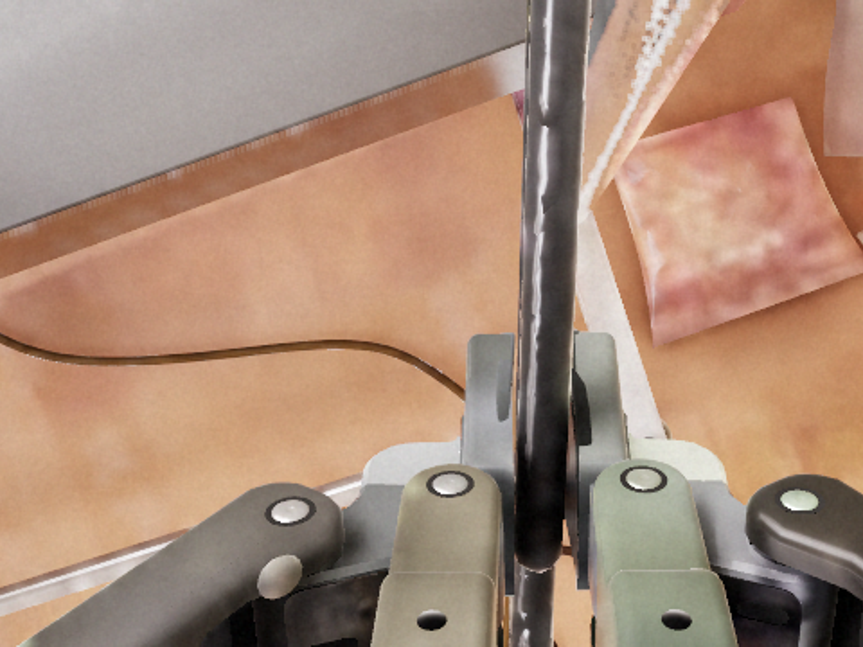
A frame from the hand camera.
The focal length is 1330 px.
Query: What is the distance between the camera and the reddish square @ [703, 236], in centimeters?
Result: 87.8cm from the camera.
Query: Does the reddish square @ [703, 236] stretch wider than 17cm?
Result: No
